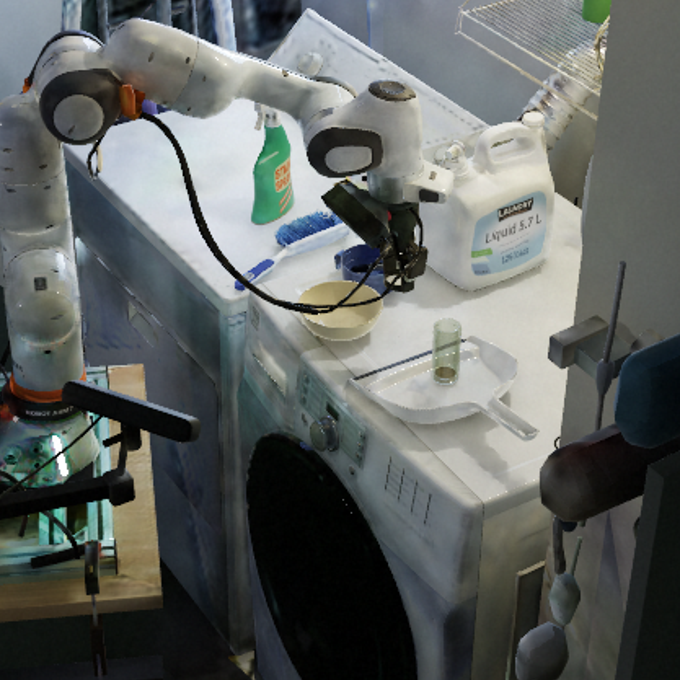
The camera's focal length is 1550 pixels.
**Depth check: is the translucent cylindrical container at column 449, row 357 in front of the green spray bottle at column 273, row 189 from the camera's point of view?**
yes

**Figure out whether the spot at pixel column 582, row 322 or the spot at pixel column 377, row 217 is nearer the camera.**
the spot at pixel column 582, row 322

**what is distance of the washing machine at column 343, row 584 to the camera
Roughly is fine.**
approximately 254 centimetres

**What is the depth value of the white dustpan at column 400, row 387? Roughly is fine.**
approximately 248 centimetres

**What's the z-distance of the spot at pixel column 444, row 408 from the camera? Roughly is fine.**
approximately 236 centimetres

**Can you see whether the spot at pixel column 491, row 485 or the spot at pixel column 605, row 247 is farther from the camera?**
the spot at pixel column 491, row 485

**From this vantage point, how far off is the spot at pixel column 75, row 410? Roughly is fine.**
approximately 245 centimetres

**Camera distance of the spot at pixel column 574, row 220? Roughly is fine.**
approximately 291 centimetres

